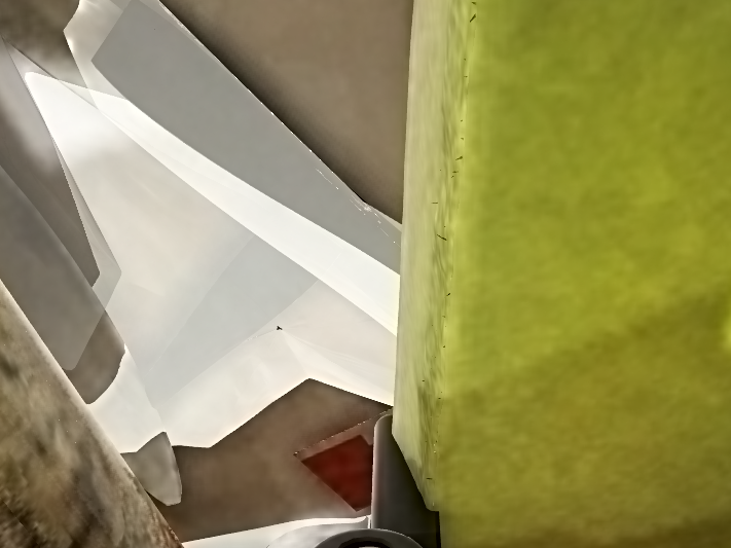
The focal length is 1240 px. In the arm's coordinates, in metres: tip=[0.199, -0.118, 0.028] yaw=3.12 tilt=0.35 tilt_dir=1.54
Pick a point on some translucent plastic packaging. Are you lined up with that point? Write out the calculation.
Translucent plastic packaging: at (229, 166)
Spot straight below the gripper: (582, 99)
Error right in the image ≈ -0.070 m
Error up in the image ≈ -0.011 m
Image right, in the arm's axes = (cos(yaw), sin(yaw)) = (cos(3.12), sin(3.12)) = (-1.000, 0.022)
Image up, in the arm's axes = (-sin(yaw), cos(yaw)) = (-0.022, -1.000)
Move = error right · image right + error up · image up = -0.070 · (-1.000, 0.022) + (-0.011) · (-0.022, -1.000) = (0.070, 0.009) m
Goal = tip + move = (0.199, -0.118) + (0.070, 0.009) = (0.269, -0.109) m
Distance to move = √(0.070² + 0.009²) = 0.071 m
Lined up (within 0.02 m)? 0.071 ≥ 0.02, so no
